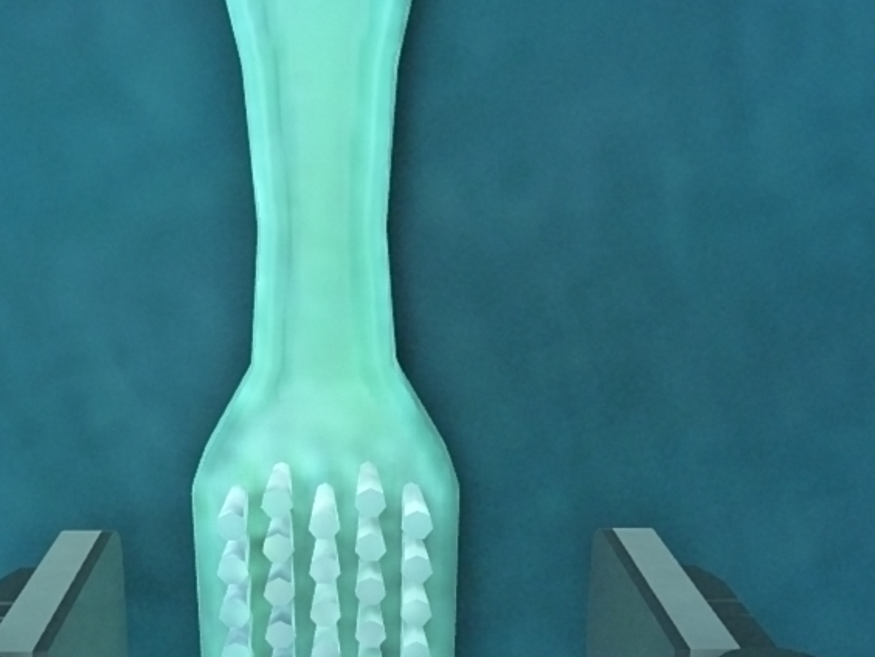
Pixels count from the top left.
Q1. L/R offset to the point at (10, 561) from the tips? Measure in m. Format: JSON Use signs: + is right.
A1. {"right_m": -0.050}

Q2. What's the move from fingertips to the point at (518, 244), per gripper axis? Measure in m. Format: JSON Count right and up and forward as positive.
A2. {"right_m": 0.022, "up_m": 0.045, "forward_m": 0.017}

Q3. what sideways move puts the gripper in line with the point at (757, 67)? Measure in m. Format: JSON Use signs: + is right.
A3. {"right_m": 0.052}

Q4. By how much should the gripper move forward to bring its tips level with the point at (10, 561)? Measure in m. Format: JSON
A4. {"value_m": 0.017}

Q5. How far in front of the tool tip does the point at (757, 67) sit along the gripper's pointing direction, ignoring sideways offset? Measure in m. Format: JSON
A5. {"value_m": 0.017}

